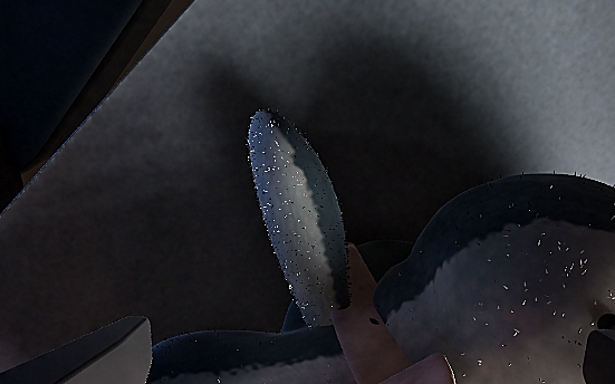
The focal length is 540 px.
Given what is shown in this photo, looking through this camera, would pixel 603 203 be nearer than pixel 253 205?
Yes

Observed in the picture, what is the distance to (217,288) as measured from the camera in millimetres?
213

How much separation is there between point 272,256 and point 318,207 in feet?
0.177

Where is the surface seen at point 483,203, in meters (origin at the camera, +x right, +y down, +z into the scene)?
(0.052, 0.003, 0.159)

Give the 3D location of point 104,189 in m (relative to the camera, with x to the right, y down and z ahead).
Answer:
(-0.075, -0.001, 0.197)

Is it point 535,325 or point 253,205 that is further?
point 253,205

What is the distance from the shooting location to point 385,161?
0.208m

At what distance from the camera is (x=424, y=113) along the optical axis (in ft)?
0.674

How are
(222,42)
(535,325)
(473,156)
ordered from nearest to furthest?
(535,325) < (222,42) < (473,156)

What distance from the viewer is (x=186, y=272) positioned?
21.0cm

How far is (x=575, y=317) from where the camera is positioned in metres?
0.131

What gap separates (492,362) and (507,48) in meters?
0.120

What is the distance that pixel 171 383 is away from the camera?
0.153 meters

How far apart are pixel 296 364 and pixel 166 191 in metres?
0.084

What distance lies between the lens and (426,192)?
214 mm

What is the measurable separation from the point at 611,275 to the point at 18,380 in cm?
13.1

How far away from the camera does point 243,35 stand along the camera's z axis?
190 millimetres

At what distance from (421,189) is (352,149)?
0.033m

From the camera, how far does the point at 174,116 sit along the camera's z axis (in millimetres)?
194

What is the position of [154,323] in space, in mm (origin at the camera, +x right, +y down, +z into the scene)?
(-61, 53, 213)

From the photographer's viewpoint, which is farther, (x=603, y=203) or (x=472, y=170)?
(x=472, y=170)

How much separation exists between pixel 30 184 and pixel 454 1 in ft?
0.549

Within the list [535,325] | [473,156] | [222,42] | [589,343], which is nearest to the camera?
[589,343]
